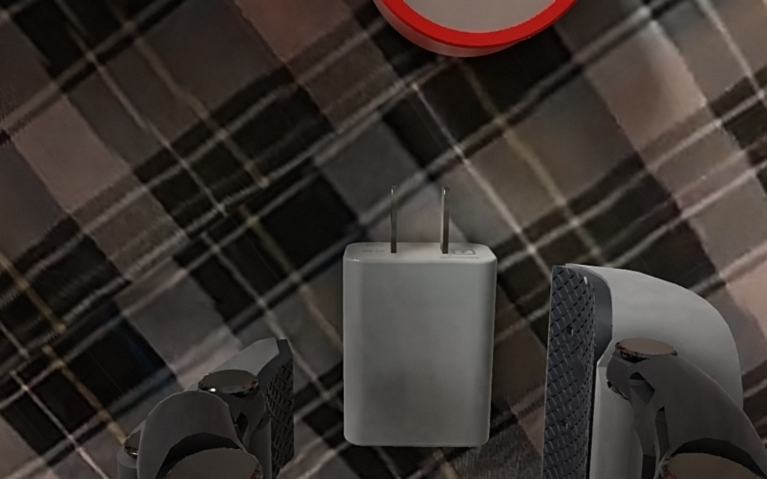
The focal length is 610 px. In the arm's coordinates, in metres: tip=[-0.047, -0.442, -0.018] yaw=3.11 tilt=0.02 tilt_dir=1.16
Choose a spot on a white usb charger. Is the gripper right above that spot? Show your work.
White usb charger: pixel (428, 293)
Going straight down, the gripper lands at: (413, 353)
Offset right in the image ~ 0.004 m
Offset up in the image ~ 0.015 m
Image right, in the arm's axes = (cos(yaw), sin(yaw)) = (cos(3.11), sin(3.11)) = (-1.000, 0.032)
Image up, in the arm's axes = (-sin(yaw), cos(yaw)) = (-0.032, -1.000)
Move = offset right * image right + offset up * image up = 0.004 * (-1.000, 0.032) + 0.015 * (-0.032, -1.000) = (-0.004, -0.015) m
Target = tip + move = (-0.047, -0.442) + (-0.004, -0.015) = (-0.051, -0.457) m
Distance to move = sqrt((-0.004)**2 + (-0.015)**2) = 0.016 m
Lined up (within 0.02 m)? 0.016 < 0.02, so yes
